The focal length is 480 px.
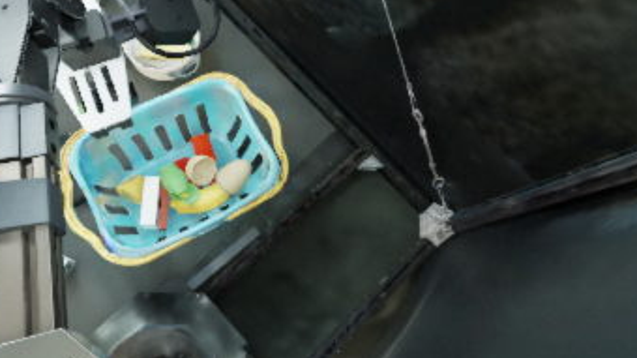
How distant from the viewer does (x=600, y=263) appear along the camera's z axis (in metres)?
0.34

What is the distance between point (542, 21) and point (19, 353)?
1.356 ft

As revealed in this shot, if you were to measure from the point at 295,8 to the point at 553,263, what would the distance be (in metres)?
0.46

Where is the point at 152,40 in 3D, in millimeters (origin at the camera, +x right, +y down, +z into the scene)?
(-148, -123, 411)

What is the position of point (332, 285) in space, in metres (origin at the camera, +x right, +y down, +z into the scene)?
(0.020, 0.157, 0.721)

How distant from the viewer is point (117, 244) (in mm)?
556

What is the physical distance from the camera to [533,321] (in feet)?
1.11

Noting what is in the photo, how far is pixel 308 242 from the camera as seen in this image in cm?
73.0

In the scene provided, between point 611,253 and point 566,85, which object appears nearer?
point 611,253

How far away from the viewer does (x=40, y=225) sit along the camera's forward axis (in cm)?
24.4

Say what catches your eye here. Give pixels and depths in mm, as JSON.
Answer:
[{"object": "yellow toy banana", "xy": [214, 197], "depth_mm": 681}, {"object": "blue basket", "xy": [133, 252], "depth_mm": 557}]

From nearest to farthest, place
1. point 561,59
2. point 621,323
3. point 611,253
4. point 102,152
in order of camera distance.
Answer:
1. point 621,323
2. point 611,253
3. point 561,59
4. point 102,152

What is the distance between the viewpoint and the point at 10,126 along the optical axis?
0.846 feet

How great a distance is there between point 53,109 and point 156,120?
36.6 cm

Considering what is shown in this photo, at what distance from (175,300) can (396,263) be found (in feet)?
1.08

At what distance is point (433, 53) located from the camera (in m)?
0.51

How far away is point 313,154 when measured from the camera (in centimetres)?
76.4

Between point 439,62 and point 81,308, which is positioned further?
point 81,308
